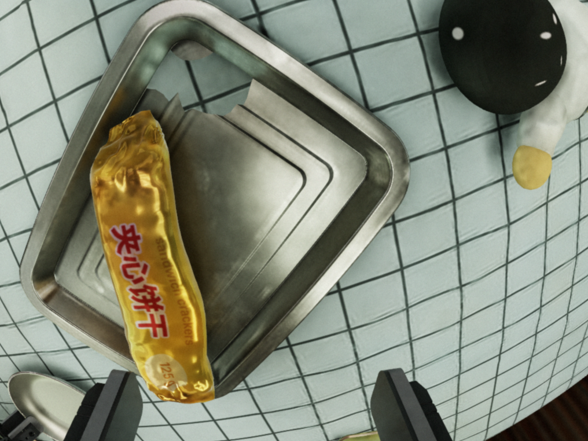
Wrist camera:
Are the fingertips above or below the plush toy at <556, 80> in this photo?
below
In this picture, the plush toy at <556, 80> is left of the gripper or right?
right
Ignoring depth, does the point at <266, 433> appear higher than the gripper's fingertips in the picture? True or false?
false
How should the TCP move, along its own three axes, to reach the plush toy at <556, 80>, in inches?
right 6.2, up 4.4, forward 2.2
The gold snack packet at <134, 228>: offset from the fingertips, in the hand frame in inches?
left 2.3, up 1.2, forward 2.7
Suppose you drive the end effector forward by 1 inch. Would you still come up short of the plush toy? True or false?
true
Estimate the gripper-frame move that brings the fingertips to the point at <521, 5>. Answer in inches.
right 5.0, up 5.7, forward 2.0
